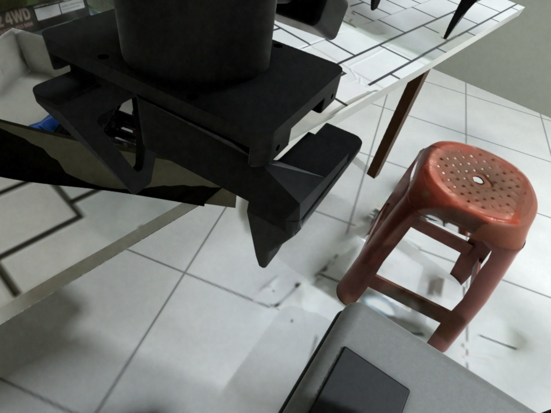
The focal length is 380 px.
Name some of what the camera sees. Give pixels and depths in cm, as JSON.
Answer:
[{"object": "red plastic stool", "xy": [455, 206], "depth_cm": 75.5}]

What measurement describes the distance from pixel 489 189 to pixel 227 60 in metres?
0.831

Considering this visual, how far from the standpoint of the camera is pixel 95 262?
32.1 centimetres

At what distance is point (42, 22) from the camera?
1.487 ft

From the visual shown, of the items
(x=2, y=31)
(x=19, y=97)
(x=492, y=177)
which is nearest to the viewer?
(x=19, y=97)

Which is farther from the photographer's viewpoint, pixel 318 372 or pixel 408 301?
pixel 408 301

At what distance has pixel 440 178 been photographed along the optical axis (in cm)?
80.3

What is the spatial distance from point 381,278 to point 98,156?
0.858 m

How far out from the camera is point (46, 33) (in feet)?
0.467

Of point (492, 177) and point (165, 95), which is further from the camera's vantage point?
point (492, 177)

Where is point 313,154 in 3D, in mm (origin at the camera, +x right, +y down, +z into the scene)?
(15, -21, 149)

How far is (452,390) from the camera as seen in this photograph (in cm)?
76.7

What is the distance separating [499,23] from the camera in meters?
0.864

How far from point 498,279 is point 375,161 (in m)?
0.684

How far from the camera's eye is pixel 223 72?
0.128m

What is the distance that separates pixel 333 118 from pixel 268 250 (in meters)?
0.365

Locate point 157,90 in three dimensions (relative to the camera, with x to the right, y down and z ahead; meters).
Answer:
(-0.039, -0.039, 0.126)

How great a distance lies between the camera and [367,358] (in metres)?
0.783
